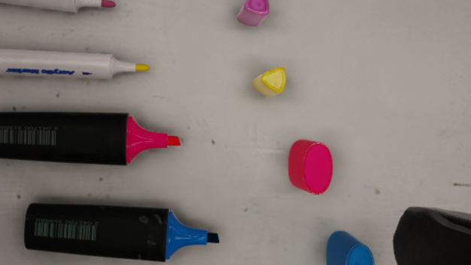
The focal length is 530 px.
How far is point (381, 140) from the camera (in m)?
0.297
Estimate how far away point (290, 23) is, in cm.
29.6
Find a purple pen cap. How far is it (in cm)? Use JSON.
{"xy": [256, 13], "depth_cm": 26.5}
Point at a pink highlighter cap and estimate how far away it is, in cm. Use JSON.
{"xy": [309, 173], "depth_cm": 26.3}
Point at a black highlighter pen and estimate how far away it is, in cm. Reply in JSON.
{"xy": [145, 232], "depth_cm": 27.2}
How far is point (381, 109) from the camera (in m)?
0.297
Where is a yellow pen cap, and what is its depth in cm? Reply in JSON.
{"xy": [271, 78], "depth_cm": 26.4}
